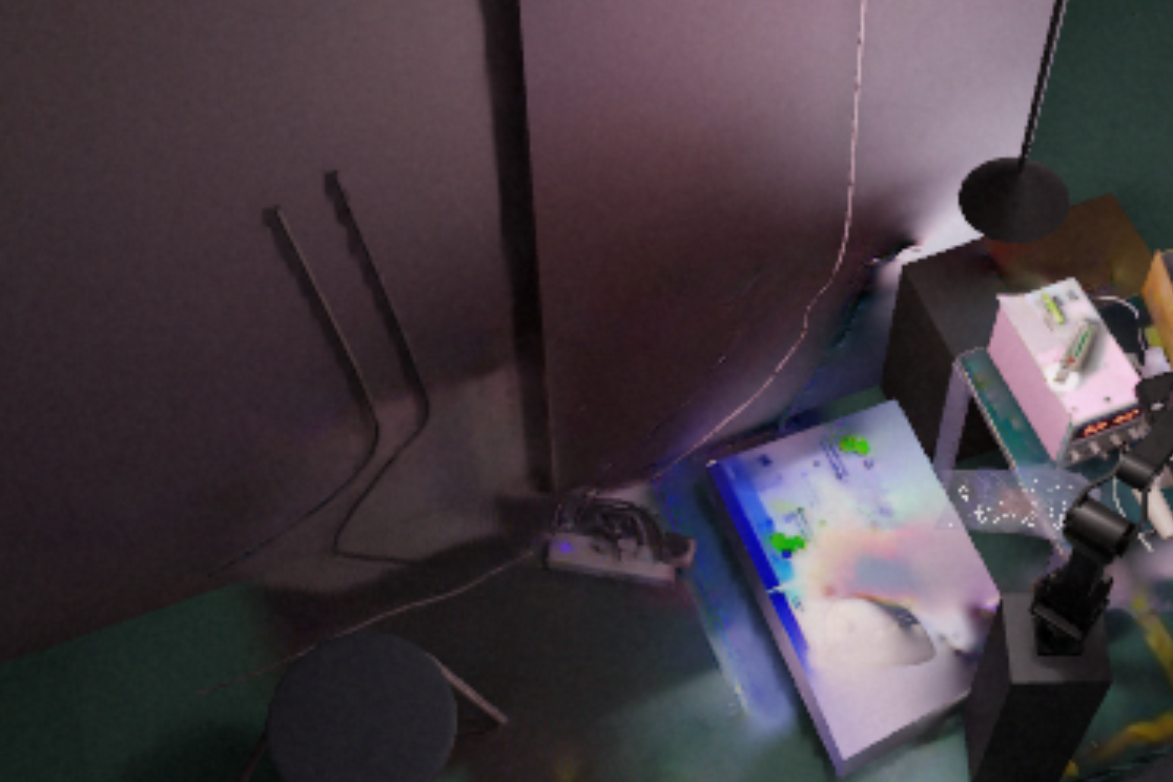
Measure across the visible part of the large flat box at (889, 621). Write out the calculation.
Real size ≈ 57.8 cm
Edge pixels: (801, 432), (937, 724)
Size in the image = √((937 - 801)² + (724 - 432)²) = 322 px
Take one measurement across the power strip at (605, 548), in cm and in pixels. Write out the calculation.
Real size ≈ 26.6 cm
Edge pixels: (552, 539), (690, 563)
Size in the image = √((690 - 552)² + (563 - 539)²) = 140 px
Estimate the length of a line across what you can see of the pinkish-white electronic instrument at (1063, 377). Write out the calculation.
Real size ≈ 18.0 cm
Edge pixels: (1019, 404), (1118, 345)
Size in the image = √((1118 - 1019)² + (404 - 345)²) = 115 px
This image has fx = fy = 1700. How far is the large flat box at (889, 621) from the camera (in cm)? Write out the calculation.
Depth = focal length × real size / size in the image = 1700 × 57.8 / 322 = 305.2 cm
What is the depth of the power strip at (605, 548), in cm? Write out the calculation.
Depth = focal length × real size / size in the image = 1700 × 26.6 / 140 = 323.0 cm
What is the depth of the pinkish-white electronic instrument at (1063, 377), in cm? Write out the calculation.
Depth = focal length × real size / size in the image = 1700 × 18.0 / 115 = 266.1 cm
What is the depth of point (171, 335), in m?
2.593
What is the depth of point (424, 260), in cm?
262.4
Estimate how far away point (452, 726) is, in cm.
274.5
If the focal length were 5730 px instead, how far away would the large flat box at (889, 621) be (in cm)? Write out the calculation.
Depth = focal length × real size / size in the image = 5730 × 57.8 / 322 = 1028.6 cm
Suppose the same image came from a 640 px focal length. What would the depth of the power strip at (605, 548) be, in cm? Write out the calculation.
Depth = focal length × real size / size in the image = 640 × 26.6 / 140 = 121.6 cm
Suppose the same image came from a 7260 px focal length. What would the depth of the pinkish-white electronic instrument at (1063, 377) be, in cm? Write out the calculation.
Depth = focal length × real size / size in the image = 7260 × 18.0 / 115 = 1136.3 cm
